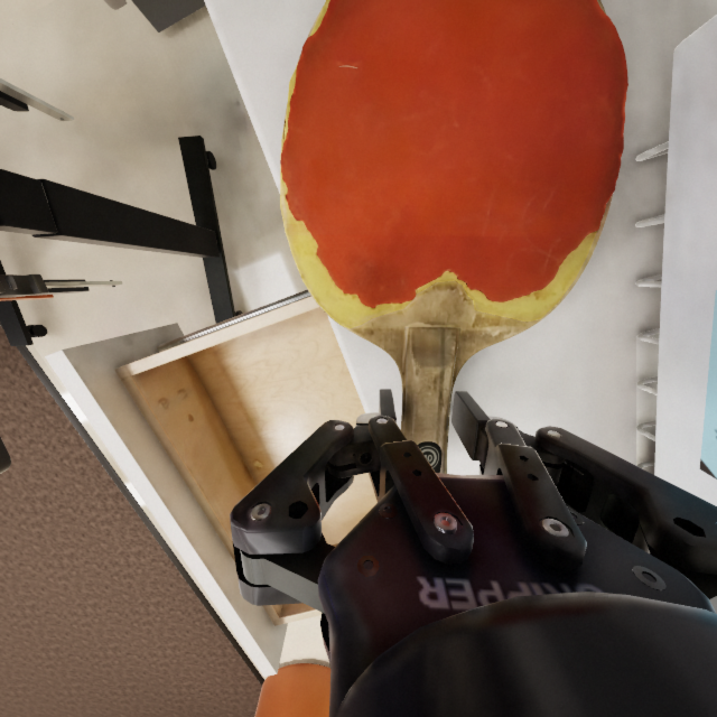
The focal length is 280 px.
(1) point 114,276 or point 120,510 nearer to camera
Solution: Point 114,276 is closer to the camera.
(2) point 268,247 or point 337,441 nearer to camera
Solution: Point 337,441 is closer to the camera.
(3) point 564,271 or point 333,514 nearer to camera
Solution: Point 564,271 is closer to the camera.
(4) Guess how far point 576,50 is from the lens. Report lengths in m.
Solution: 0.111 metres, roughly.
